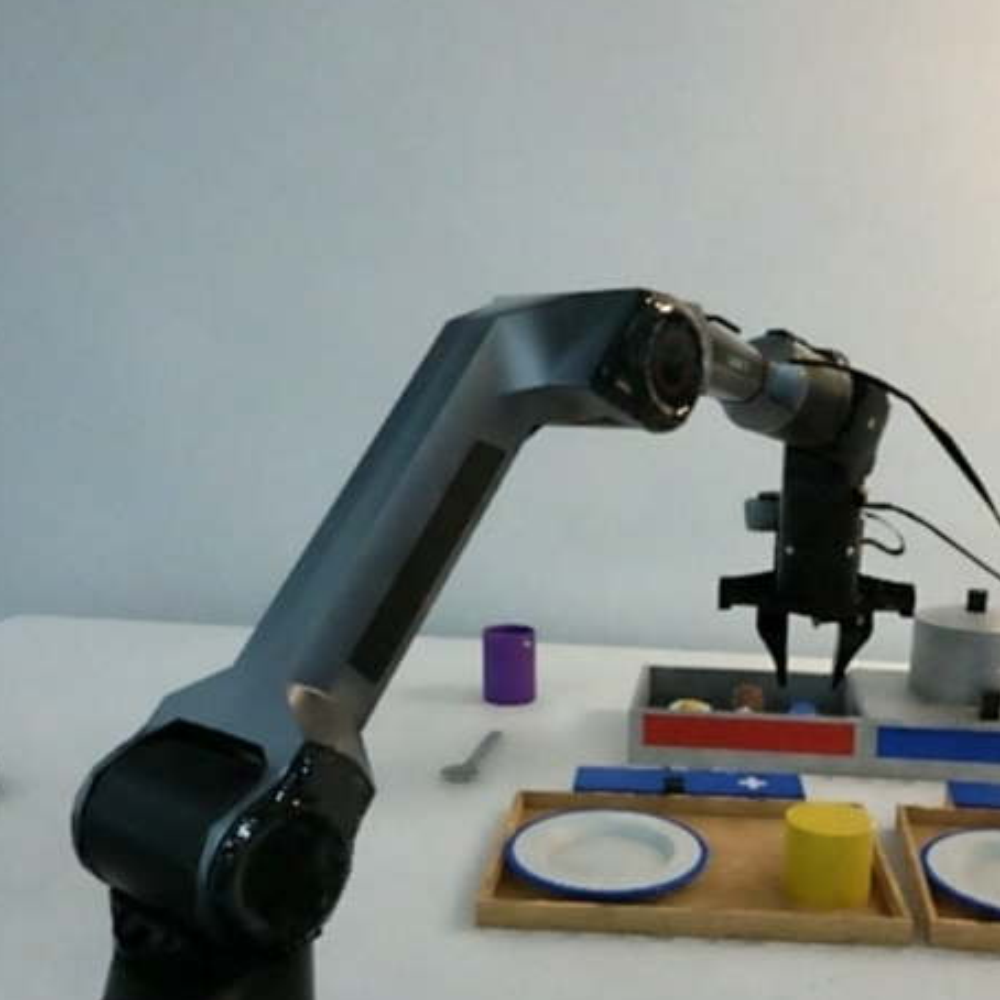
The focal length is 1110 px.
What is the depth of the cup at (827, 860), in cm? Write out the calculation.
True size: about 6.5 cm
Opposite edges: (824, 909), (831, 801)
Apparent size = sqrt((831 - 824)^2 + (909 - 801)^2) = 108 px
Distance = focal length * true size / apparent size = 1110 * 6.5 / 108 = 66.8 cm
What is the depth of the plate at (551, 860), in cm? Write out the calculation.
True size: about 12.2 cm
Opposite edges: (506, 853), (708, 853)
Apparent size = 708 - 506 = 202 px
Distance = focal length * true size / apparent size = 1110 * 12.2 / 202 = 67.0 cm
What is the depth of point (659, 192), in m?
1.108
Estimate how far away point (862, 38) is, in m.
1.041
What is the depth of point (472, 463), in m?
0.460
